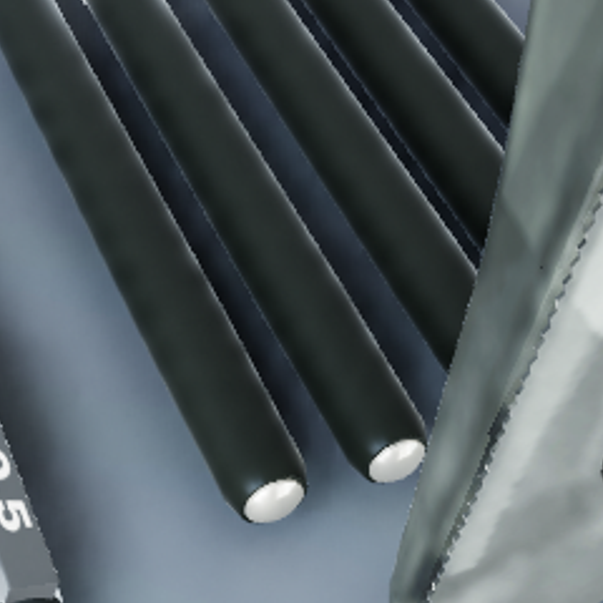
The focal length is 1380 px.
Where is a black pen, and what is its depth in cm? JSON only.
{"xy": [342, 3], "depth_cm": 20.8}
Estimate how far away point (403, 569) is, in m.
0.103
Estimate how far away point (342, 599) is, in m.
0.155
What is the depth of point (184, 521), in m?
0.159
